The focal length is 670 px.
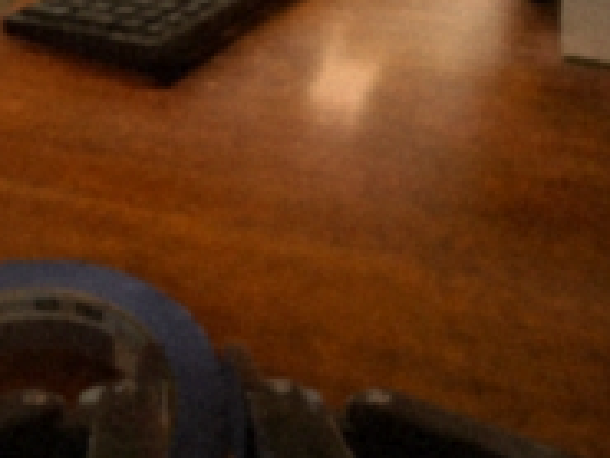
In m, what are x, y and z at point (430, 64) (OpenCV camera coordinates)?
(0.070, -0.101, 0.432)

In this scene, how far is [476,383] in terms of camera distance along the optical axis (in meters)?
0.24

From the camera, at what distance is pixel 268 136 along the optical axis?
0.34 meters

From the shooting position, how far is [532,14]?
512 mm

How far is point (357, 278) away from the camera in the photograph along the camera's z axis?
27.0cm

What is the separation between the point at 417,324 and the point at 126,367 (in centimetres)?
10.9

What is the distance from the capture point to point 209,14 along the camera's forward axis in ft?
1.34

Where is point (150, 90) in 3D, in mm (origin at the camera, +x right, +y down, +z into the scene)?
(-90, -79, 370)

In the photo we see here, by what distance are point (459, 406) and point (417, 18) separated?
33.2cm

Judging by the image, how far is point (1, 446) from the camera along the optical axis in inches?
4.33

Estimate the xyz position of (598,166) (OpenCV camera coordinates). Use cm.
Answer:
(13.3, -3.0, 35.7)

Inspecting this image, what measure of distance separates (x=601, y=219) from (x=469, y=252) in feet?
0.22

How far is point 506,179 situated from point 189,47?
193mm

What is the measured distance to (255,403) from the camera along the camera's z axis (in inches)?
5.17

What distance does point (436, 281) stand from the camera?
0.903 ft

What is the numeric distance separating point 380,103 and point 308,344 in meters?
0.19

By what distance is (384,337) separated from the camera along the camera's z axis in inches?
9.76
